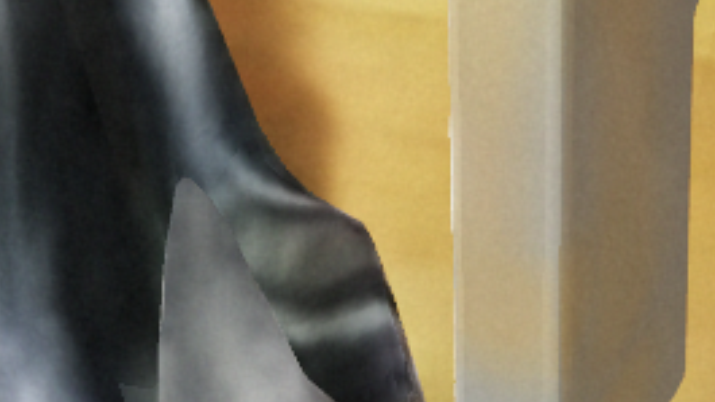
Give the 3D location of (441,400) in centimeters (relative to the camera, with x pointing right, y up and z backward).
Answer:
(2.6, -6.2, -133.3)

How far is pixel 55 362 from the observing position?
3.959 ft

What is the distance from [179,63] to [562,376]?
0.715 metres

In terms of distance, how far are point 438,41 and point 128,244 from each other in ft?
0.737

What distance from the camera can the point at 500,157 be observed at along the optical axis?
53.6 cm

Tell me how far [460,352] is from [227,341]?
1.891ft

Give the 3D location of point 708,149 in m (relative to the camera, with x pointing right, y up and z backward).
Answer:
(0.115, 0.017, -1.396)

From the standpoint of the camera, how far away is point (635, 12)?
21.12 inches

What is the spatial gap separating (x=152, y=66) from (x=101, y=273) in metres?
0.072

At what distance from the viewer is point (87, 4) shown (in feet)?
3.987

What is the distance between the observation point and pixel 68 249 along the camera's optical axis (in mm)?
1215

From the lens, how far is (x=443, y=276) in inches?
53.76

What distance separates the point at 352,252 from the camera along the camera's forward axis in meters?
1.277

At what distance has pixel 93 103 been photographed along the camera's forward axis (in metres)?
1.217

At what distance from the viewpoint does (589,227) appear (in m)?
0.552

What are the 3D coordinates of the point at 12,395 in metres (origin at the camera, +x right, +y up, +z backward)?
(-0.096, -0.054, -1.197)

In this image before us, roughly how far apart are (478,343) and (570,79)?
5.6 cm
